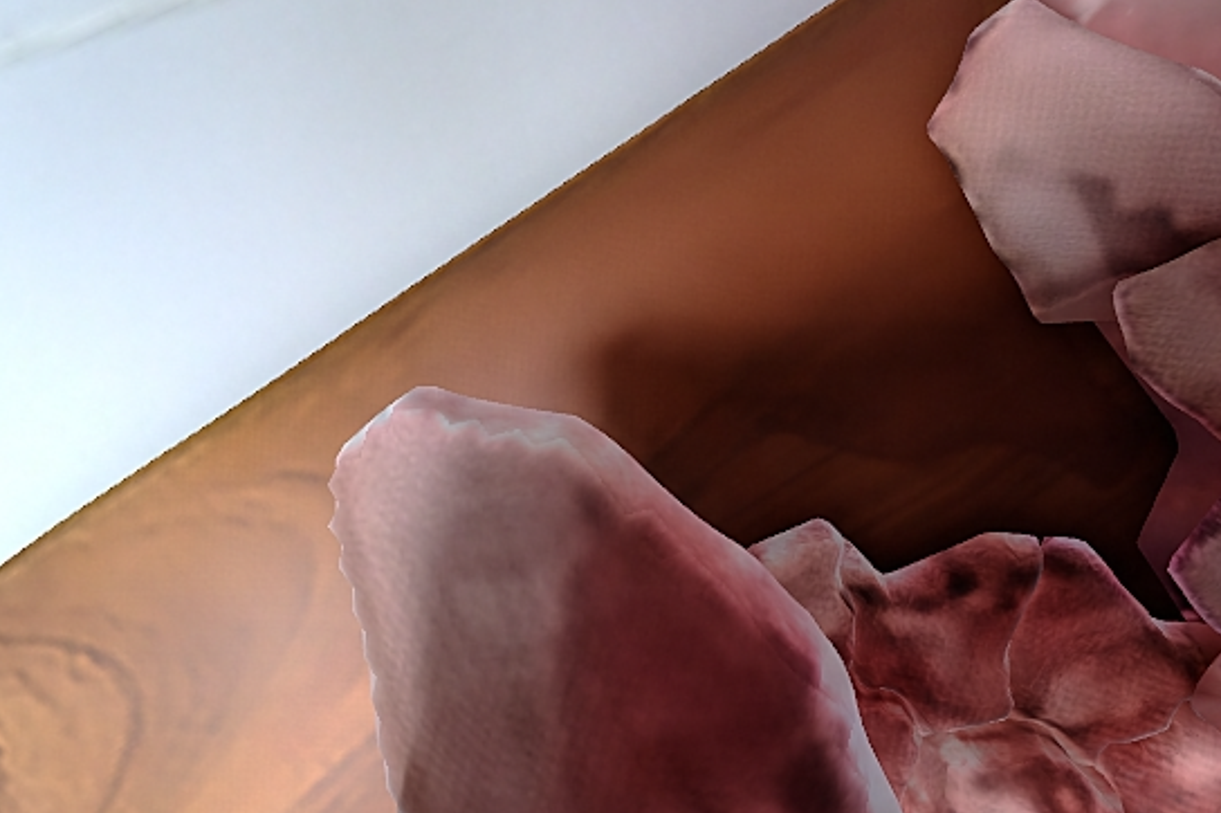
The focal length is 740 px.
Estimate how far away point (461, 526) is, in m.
0.073
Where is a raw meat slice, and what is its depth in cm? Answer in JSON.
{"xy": [661, 683], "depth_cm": 7.3}
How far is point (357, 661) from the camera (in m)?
0.139
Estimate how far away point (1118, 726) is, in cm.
13.0
